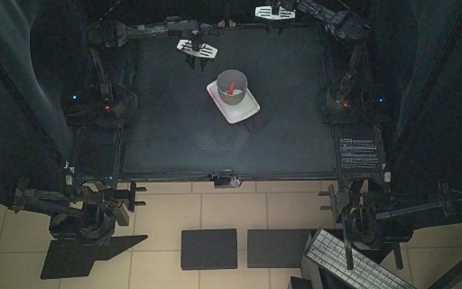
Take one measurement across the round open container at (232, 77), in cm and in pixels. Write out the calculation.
True size ≈ 14.6 cm
Edges: (231, 69), (231, 105)
Apparent size = 105 − 69 = 36 px
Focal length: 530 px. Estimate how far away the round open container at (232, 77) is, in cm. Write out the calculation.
Depth = focal length × true size ÷ apparent size = 530 × 14.6 ÷ 36 = 214.9 cm
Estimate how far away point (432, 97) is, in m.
1.586
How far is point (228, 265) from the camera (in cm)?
258.0
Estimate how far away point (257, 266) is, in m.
2.605
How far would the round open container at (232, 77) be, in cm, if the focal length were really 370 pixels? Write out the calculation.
Depth = focal length × true size ÷ apparent size = 370 × 14.6 ÷ 36 = 150.1 cm
